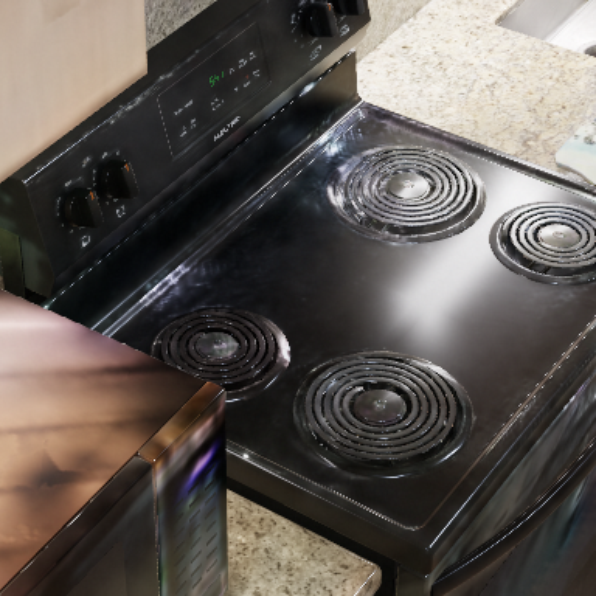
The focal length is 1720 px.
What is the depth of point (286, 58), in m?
2.462
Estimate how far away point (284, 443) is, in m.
2.149
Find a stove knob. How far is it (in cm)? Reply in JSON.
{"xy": [117, 183], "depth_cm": 219.2}
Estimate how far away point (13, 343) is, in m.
1.868
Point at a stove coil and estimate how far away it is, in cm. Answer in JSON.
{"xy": [219, 349], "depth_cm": 226.2}
